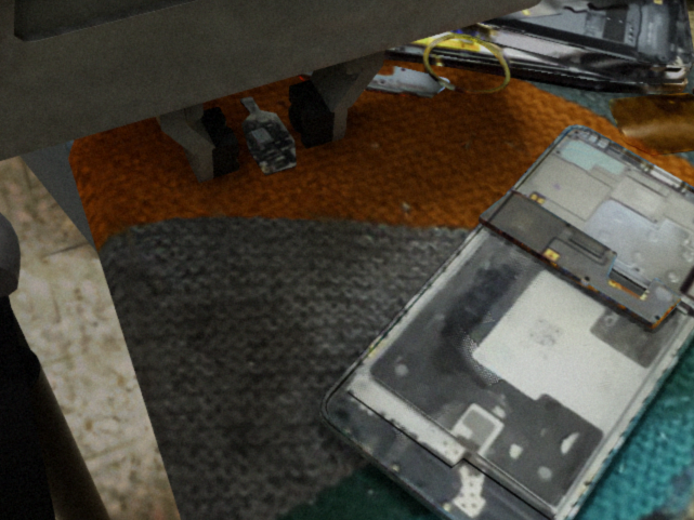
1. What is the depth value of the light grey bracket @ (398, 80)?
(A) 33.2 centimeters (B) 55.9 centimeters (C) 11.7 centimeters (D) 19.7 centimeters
(A)
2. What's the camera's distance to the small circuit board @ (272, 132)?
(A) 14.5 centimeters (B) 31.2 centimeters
(B)
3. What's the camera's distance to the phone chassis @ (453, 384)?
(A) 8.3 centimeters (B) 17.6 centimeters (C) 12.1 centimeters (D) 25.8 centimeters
(D)
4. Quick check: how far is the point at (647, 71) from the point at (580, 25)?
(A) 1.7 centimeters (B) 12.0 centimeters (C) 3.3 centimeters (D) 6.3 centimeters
(C)
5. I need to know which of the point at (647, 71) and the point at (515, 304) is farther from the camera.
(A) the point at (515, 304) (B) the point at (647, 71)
(B)
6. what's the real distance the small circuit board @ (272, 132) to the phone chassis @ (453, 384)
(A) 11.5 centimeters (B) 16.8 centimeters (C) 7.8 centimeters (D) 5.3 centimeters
(A)
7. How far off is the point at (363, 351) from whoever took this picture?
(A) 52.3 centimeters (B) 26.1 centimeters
(B)
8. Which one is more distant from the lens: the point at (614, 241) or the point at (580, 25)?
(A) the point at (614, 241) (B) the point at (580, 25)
(B)
